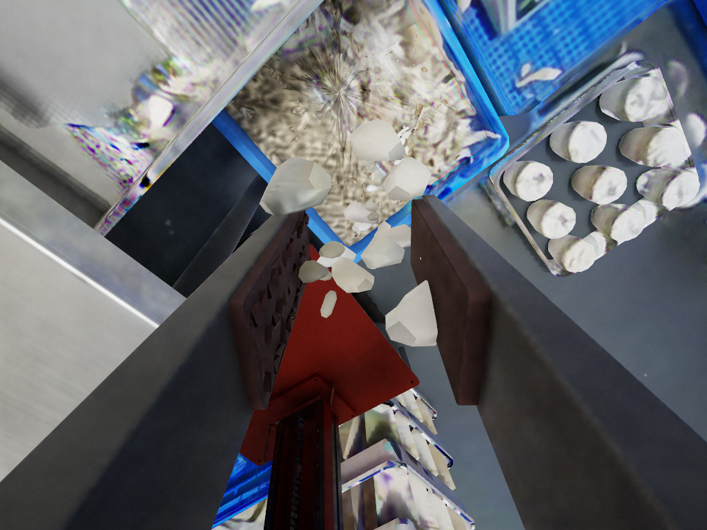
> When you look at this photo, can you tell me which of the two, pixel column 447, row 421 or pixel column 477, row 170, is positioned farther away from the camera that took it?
pixel column 447, row 421
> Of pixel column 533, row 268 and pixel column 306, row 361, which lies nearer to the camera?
pixel column 306, row 361
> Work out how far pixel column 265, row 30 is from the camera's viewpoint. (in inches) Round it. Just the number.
12
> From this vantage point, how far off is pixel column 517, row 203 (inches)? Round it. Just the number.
39
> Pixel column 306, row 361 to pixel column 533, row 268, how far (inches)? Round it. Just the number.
31
